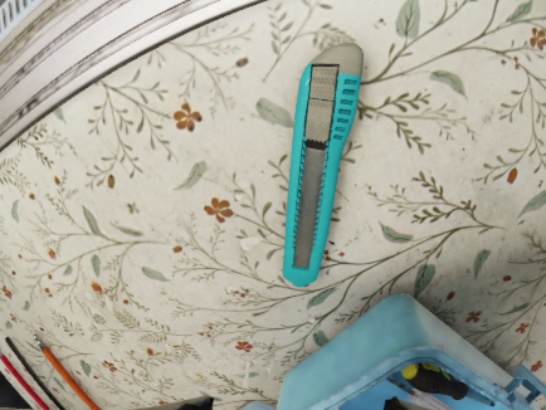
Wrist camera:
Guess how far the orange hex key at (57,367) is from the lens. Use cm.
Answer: 27.9 cm
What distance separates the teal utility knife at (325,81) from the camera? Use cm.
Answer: 16.8 cm
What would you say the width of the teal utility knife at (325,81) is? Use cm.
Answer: 2.8 cm
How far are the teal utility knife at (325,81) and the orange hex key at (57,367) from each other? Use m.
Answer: 0.447 m
